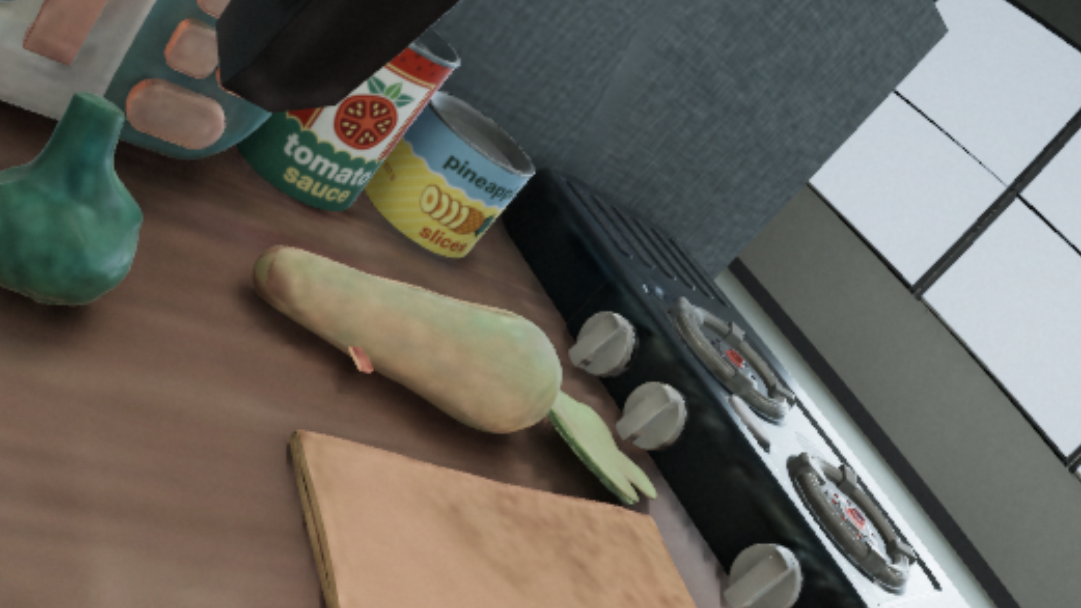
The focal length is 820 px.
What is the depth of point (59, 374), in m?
0.174
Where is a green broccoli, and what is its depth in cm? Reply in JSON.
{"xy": [44, 212], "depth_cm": 16.5}
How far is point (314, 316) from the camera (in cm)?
25.8
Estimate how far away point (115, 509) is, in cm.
16.1
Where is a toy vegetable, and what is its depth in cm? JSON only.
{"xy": [482, 391], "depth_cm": 27.7}
